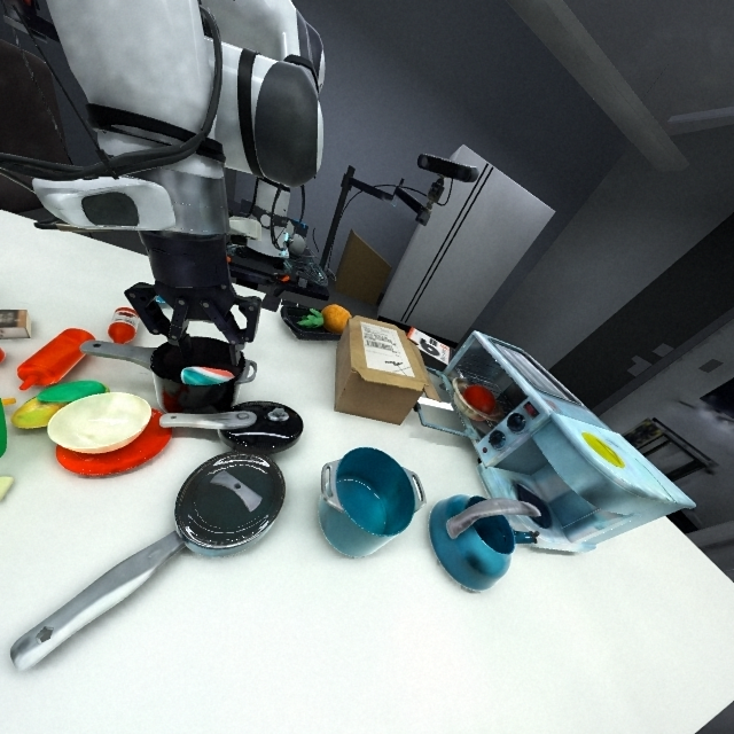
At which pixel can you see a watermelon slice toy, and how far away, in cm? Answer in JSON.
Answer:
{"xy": [192, 375], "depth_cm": 30.7}

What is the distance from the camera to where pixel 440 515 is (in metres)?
0.364

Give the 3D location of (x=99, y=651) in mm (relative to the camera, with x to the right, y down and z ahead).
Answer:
(-212, 226, 188)

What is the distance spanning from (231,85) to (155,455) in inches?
16.08

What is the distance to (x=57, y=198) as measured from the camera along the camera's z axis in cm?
16.2

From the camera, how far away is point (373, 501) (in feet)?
1.220

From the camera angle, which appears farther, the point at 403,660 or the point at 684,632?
the point at 684,632

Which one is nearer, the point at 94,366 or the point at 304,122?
the point at 304,122

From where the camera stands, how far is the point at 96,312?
17.26 inches

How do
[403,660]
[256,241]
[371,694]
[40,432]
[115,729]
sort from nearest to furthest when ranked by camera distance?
[115,729] → [371,694] → [403,660] → [40,432] → [256,241]

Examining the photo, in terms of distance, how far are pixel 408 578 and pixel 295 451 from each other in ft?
0.770

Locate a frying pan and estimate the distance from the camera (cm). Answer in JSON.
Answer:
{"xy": [99, 602], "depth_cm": 18.9}

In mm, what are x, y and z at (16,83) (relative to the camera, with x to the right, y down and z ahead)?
(-1564, -1267, 1058)

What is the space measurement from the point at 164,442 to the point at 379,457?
11.42 inches

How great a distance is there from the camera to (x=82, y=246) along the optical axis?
0.571m

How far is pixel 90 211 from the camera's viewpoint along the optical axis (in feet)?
0.568

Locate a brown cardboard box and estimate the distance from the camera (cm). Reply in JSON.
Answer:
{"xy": [369, 379], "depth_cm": 42.4}

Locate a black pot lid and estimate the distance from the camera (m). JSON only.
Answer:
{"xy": [268, 421], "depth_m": 0.366}

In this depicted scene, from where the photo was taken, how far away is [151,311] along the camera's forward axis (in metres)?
0.289

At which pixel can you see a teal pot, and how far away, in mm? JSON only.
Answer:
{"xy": [371, 481], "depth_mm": 385}

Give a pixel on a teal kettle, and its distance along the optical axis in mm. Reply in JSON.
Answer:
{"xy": [478, 524], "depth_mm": 414}

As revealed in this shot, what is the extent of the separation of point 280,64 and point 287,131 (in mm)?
55

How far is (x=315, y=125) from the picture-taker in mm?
247
